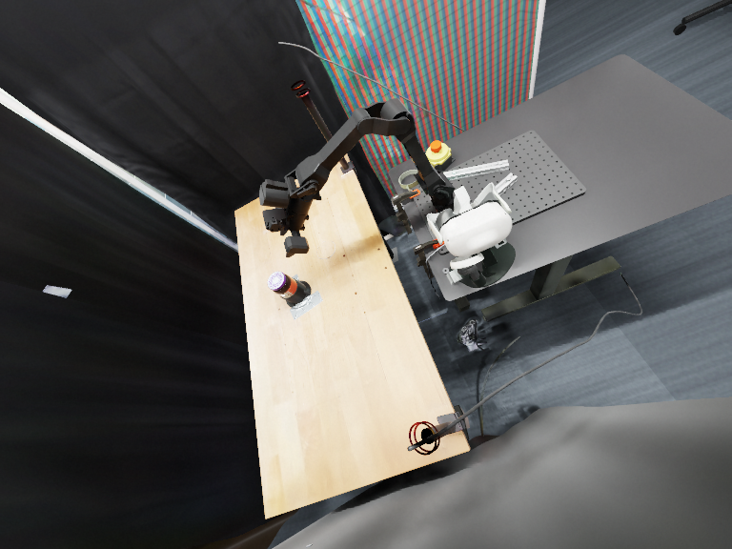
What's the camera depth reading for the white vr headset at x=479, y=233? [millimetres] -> 719 mm.
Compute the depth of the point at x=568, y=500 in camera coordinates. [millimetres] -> 261 mm.
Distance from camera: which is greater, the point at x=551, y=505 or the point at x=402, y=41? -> The point at x=402, y=41.
